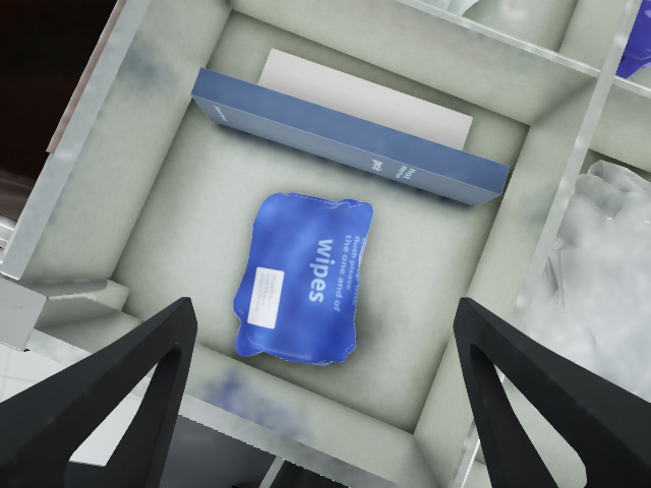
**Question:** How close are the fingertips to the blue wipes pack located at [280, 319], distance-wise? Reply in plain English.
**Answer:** Straight-line range from the fingertips to the blue wipes pack located at [280, 319]: 10.0 centimeters.

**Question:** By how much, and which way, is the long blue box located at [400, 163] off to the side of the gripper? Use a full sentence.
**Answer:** Measured sideways from the fingers, the position of the long blue box located at [400, 163] is 4.2 centimeters right.

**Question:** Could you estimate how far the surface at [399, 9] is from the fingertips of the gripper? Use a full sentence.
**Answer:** The separation between the fingertips and the surface at [399, 9] measures 16.3 centimeters.

